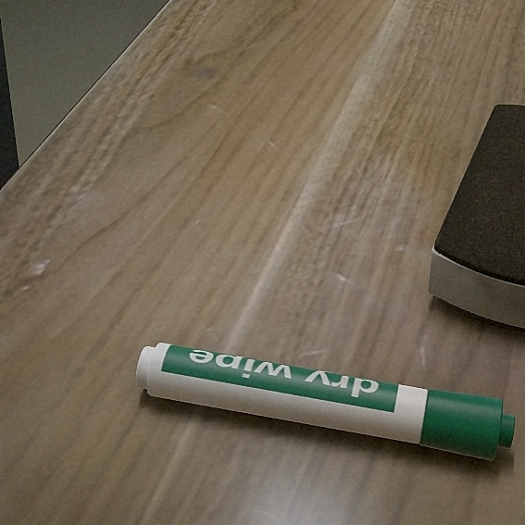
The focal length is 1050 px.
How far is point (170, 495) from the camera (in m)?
0.299
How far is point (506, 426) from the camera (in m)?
0.313
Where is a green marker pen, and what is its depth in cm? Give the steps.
Position in the image: (186, 372)
Edge pixels: (137, 361), (513, 433)
Span in the image = sqrt((513 - 137)^2 + (433 - 361)^2) = 383 px
Real span ≈ 11.5 cm
Distance from the camera = focal length * real span / span in the image = 1050 * 11.5 / 383 = 31.5 cm
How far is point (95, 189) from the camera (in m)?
0.408
